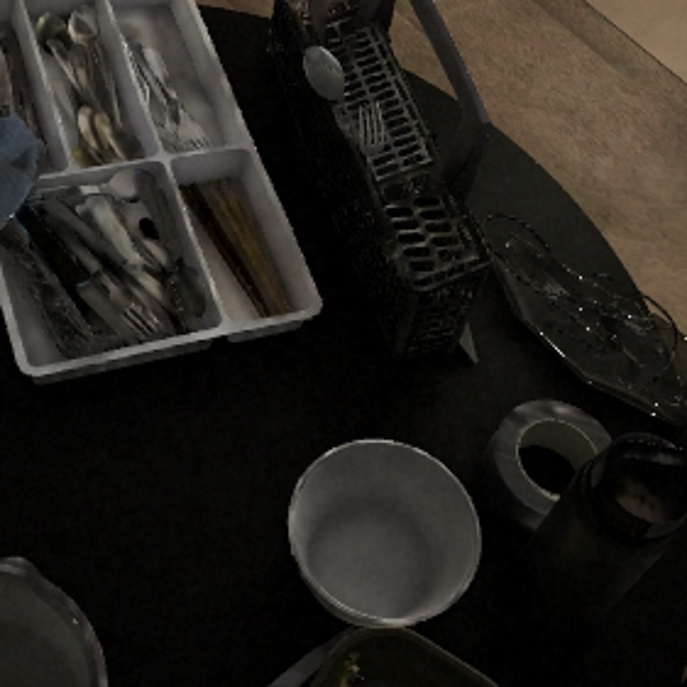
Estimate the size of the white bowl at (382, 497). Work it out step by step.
True size ≈ 16.2 cm
Edges: (288, 534), (481, 534)
Size in the image = 481 − 288 = 193 px
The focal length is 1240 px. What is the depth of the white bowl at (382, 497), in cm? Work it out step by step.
Distance from the camera = focal length × true size / size in the image = 1240 × 16.2 / 193 = 104.1 cm
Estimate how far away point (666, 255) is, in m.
2.368
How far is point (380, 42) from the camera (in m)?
1.289
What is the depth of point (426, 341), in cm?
122.8
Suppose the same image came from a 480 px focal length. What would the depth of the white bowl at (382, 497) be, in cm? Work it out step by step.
Distance from the camera = focal length × true size / size in the image = 480 × 16.2 / 193 = 40.3 cm
